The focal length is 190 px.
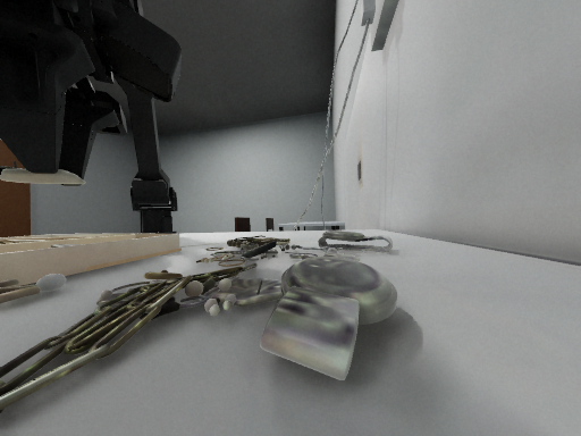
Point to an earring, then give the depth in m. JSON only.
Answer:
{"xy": [30, 290], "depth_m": 0.093}

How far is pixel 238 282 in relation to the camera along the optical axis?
101 mm

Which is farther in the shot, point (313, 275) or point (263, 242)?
point (263, 242)

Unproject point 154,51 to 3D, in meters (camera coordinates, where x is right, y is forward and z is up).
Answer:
(-0.106, 0.146, 0.130)

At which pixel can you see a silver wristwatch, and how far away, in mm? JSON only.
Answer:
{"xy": [362, 291], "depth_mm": 54}

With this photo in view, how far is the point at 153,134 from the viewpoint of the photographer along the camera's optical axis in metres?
0.402

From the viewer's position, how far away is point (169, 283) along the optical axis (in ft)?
0.273

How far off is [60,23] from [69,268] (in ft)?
0.506

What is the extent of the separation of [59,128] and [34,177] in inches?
1.49

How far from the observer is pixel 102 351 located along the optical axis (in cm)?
4.8

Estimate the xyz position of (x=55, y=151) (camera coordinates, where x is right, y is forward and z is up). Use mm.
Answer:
(-143, 114, 40)

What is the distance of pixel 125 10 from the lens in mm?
137

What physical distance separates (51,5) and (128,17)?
0.055 m

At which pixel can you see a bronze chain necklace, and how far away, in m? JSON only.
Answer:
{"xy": [84, 334], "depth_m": 0.056}

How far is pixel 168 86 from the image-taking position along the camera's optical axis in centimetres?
17.1

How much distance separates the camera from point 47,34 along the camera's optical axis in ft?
0.317

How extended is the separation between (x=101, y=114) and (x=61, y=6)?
87 mm

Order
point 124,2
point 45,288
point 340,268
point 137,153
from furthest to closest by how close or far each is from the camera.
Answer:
point 137,153 → point 124,2 → point 45,288 → point 340,268

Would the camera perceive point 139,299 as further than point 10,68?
No

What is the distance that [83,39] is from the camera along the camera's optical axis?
0.426ft
